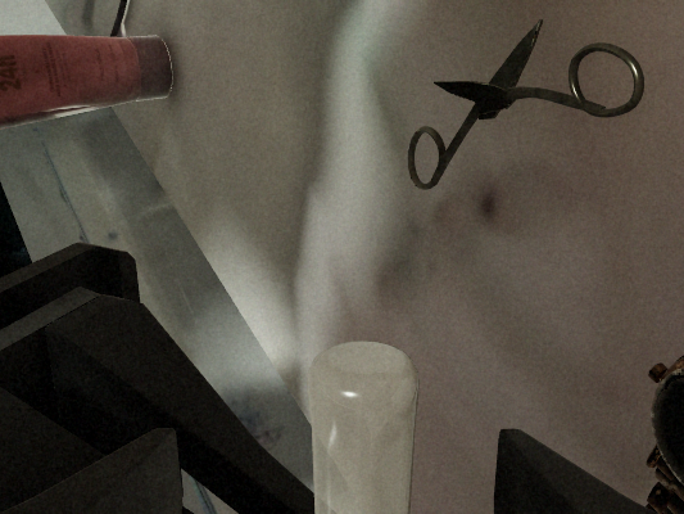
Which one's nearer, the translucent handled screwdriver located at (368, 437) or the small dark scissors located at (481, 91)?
translucent handled screwdriver
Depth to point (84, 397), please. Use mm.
157
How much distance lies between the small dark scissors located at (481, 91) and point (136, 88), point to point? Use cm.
28.7
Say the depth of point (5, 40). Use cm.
45.4
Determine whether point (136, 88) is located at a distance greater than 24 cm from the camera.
yes
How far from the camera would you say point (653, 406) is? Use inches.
8.2
